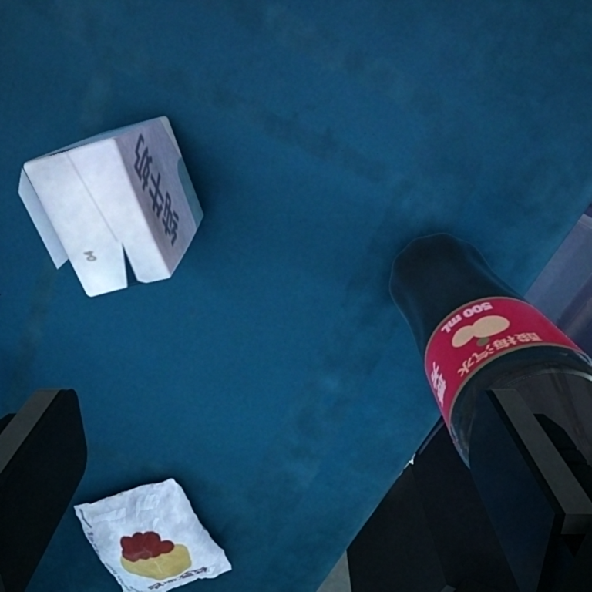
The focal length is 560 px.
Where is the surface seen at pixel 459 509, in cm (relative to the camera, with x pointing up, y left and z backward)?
(-22.8, -17.4, -59.3)

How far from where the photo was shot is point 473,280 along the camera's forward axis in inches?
10.74

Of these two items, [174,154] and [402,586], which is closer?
[174,154]

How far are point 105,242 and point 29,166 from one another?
1.66 inches

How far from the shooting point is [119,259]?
0.243m

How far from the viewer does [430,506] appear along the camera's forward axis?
569 mm

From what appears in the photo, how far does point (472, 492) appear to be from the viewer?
63.8cm

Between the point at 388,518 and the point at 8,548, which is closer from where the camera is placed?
the point at 8,548

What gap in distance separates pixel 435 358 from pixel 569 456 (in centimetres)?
14.3

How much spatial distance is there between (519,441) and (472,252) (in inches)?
9.34

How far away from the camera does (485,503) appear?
0.113 m

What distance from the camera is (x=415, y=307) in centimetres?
29.2

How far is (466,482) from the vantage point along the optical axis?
2.137ft

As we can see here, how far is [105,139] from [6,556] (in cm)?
17.4

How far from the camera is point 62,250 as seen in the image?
240mm

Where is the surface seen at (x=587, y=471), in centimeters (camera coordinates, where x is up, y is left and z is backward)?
(-3.1, -5.1, -9.7)

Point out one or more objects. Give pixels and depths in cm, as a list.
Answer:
- white snack packet (121,529): 41.2 cm
- white carton (115,240): 23.9 cm

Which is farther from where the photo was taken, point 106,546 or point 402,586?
point 402,586
